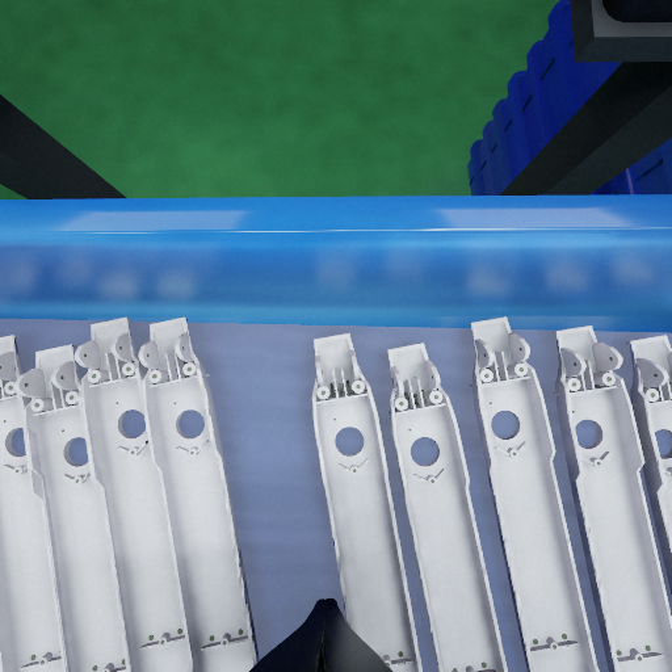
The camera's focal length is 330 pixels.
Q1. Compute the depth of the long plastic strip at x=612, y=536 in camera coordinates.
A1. ~5.9 inches

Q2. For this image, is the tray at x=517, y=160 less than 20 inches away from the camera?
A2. No

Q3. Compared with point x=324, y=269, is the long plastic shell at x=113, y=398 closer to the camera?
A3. No

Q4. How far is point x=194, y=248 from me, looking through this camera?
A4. ~4.1 inches

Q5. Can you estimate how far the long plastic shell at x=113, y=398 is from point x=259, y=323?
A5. ~3.0 inches

